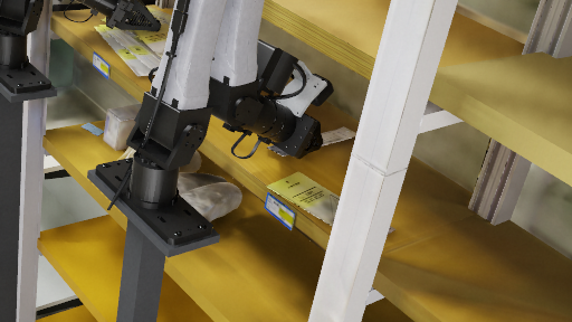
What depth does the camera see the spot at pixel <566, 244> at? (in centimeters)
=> 121.1 centimetres.
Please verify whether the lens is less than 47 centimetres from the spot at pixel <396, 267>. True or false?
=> False.
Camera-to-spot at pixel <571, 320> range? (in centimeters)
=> 104.9 centimetres.
